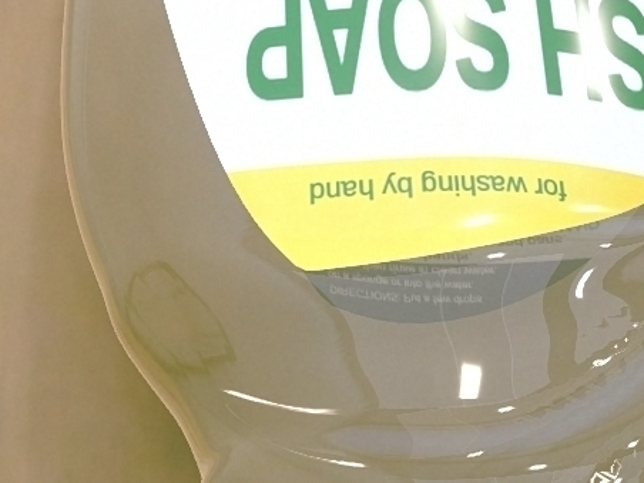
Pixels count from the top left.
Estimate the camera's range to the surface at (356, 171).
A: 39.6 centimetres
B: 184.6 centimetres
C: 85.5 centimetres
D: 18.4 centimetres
D

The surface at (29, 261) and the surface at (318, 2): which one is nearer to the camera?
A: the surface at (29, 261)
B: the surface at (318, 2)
B

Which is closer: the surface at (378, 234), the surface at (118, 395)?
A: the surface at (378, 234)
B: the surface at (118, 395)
A

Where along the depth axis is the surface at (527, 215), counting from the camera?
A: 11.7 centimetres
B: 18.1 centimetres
B

